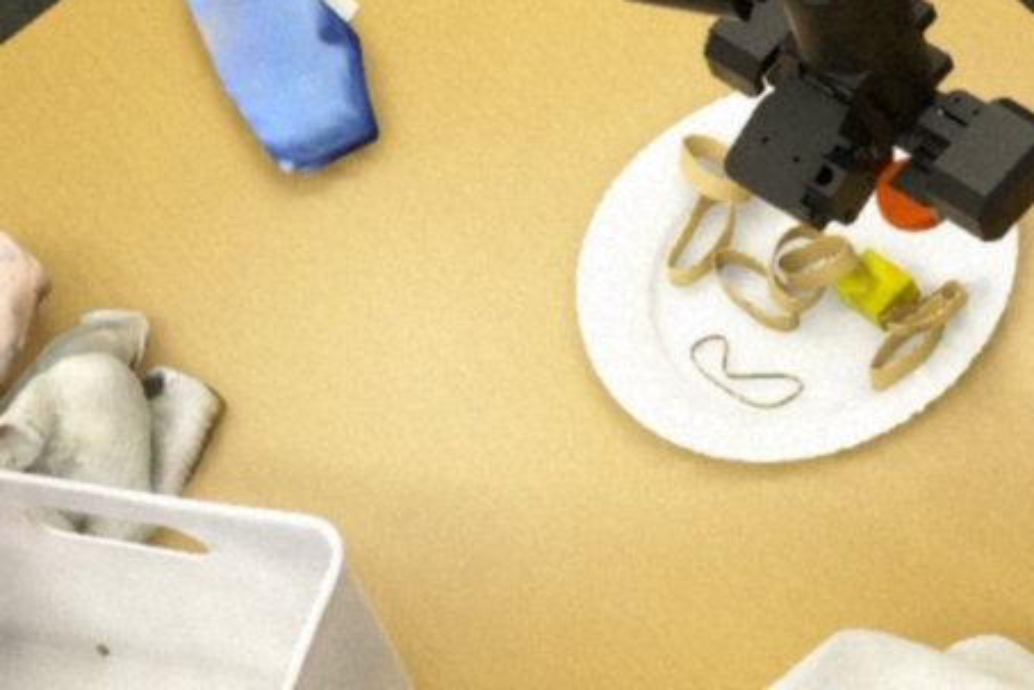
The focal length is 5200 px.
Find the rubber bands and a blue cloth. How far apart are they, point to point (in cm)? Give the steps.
Rubber bands: at (950, 292), depth ≈ 255.5 cm
Blue cloth: at (258, 53), depth ≈ 275.7 cm
Gap in the image plane ≈ 37.8 cm
Depth gap = 275.7 - 255.5 = 20.2 cm
Total distance = √(gap in the image plane² + depth gap²) = √(37.8² + 20.2²) = 42.9 cm
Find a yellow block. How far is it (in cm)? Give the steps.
Location: (871, 294)
Opposite edges: (855, 311), (897, 266)
Span in the image = √((897 - 855)² + (311 - 266)²) = 62 px
Physical span ≈ 3.0 cm
Depth = focal length × physical span / span in the image = 5200 × 3.0 / 62 = 251.6 cm
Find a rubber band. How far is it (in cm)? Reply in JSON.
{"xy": [688, 231], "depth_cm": 262.2}
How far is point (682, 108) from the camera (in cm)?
268.1
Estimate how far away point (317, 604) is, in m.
2.364
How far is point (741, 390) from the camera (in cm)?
256.8
